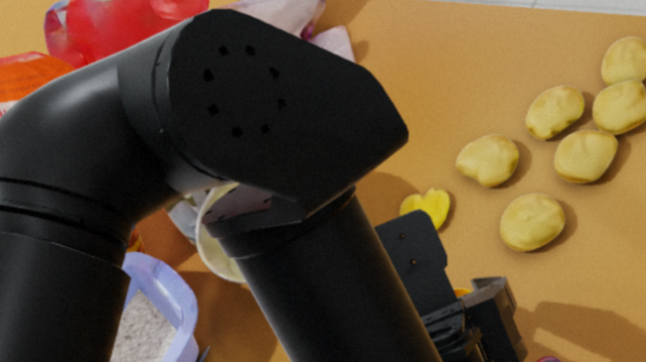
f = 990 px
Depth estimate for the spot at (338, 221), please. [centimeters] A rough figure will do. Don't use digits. fifty-one centimetres
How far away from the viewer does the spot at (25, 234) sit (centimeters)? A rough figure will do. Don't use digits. forty-one centimetres
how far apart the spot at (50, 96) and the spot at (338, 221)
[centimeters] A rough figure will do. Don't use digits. sixteen centimetres
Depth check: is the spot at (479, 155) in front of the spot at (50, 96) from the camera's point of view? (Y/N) N
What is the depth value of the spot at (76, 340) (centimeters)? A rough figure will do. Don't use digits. forty-one centimetres
